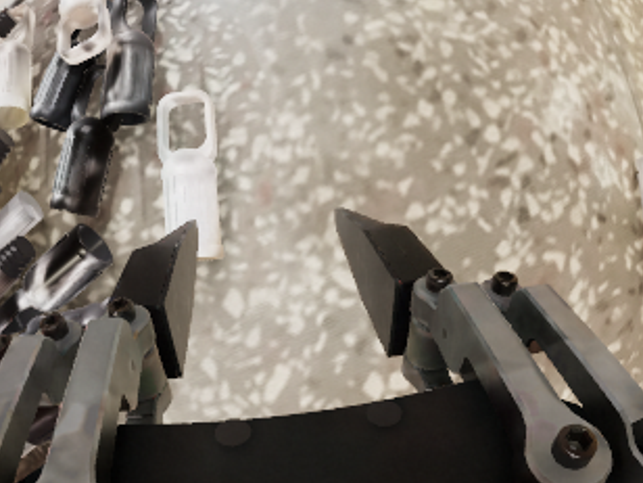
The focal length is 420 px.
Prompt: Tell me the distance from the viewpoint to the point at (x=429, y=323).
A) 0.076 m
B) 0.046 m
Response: A

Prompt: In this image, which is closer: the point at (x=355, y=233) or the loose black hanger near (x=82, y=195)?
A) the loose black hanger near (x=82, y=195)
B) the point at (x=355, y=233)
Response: B

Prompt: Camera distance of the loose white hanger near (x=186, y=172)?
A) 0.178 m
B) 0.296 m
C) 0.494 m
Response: A

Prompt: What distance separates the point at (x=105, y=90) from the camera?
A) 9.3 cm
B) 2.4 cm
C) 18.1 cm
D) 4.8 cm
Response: C

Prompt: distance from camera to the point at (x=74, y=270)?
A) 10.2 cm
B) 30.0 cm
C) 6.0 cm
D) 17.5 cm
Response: D

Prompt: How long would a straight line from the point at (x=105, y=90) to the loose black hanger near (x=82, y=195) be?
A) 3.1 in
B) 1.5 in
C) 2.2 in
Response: C

